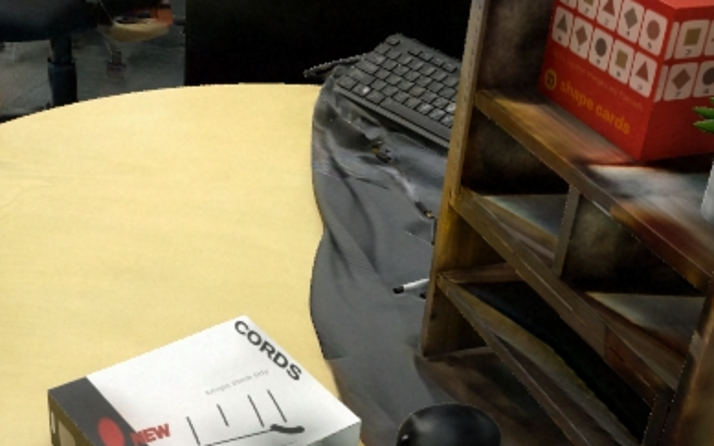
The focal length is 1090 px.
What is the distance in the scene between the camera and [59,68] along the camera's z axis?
2.653 meters

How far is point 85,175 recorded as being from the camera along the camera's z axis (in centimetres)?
123.3

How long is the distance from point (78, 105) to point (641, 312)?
0.882 m

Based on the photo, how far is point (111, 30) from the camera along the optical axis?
2388 millimetres

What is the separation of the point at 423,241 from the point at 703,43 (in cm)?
47.7

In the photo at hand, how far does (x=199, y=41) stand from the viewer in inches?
65.65

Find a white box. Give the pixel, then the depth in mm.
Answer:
(166, 417), 798 mm

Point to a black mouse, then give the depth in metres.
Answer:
[463, 441], 0.851 metres

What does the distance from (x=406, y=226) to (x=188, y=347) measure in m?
0.370

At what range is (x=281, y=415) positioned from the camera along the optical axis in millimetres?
814

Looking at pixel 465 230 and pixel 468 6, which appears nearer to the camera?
pixel 465 230

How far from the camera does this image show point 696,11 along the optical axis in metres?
0.712

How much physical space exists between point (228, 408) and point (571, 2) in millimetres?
390

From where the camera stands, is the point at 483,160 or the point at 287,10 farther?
the point at 287,10

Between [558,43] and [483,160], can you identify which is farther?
[483,160]

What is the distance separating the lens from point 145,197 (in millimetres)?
1201

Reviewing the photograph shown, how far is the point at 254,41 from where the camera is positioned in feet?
5.445

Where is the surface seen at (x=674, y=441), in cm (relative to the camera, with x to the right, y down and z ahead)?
(19.2, 13.3, 67.4)

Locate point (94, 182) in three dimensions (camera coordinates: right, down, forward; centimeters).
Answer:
(-29.8, -4.6, 122.0)
